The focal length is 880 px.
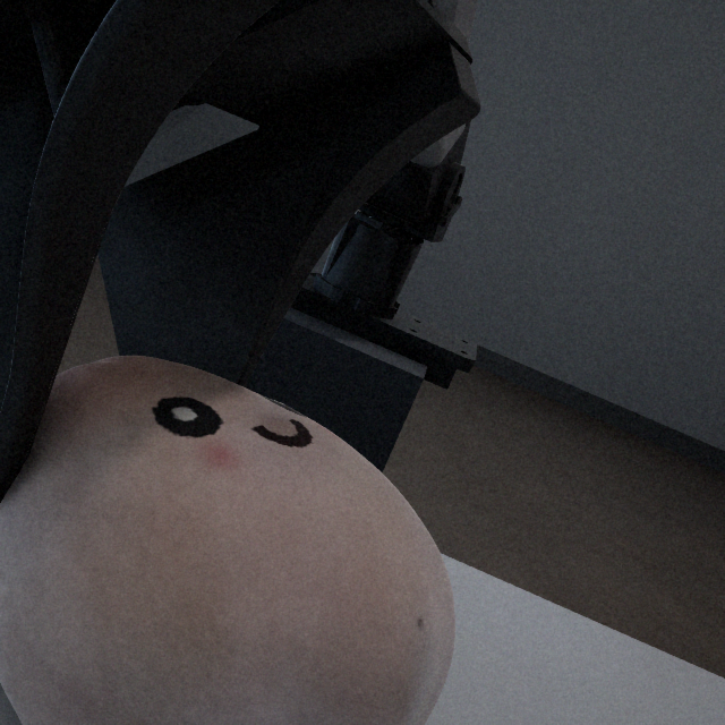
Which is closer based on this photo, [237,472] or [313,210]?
[237,472]

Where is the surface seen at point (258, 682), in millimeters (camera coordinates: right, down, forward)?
(-16, 49, 133)

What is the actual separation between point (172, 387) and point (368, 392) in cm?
44.3

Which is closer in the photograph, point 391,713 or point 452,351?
point 391,713

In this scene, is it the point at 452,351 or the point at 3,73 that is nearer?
the point at 3,73

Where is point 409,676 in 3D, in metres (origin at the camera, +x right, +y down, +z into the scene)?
(0.008, 0.054, 0.152)

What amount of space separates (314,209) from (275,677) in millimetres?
106

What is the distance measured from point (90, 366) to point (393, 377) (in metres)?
0.438

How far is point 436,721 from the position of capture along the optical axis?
242 mm

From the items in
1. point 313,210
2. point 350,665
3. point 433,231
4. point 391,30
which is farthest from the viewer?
point 433,231

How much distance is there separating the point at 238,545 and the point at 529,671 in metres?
0.180

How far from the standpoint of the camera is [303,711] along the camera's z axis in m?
0.137

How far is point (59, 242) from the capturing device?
0.131m

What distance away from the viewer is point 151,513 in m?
0.139

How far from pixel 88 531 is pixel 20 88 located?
7.0cm

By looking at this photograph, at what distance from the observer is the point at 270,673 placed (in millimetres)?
134

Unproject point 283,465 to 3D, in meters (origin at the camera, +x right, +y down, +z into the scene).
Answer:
(-0.014, 0.018, 0.155)

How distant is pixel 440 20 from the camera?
0.590 feet

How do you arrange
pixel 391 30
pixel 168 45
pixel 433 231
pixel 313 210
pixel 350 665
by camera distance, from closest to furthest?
pixel 168 45 < pixel 350 665 < pixel 391 30 < pixel 313 210 < pixel 433 231

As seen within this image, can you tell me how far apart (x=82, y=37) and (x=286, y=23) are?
44 mm

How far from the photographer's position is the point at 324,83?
19.3 centimetres

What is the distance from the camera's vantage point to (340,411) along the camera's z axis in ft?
1.999

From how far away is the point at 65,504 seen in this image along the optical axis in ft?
0.462
